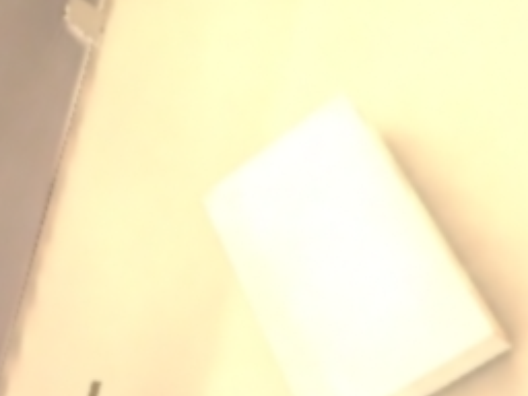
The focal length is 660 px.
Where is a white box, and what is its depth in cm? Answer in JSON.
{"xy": [353, 269], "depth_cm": 53.2}
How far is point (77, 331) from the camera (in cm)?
74.7
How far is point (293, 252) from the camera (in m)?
0.56
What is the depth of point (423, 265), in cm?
51.0
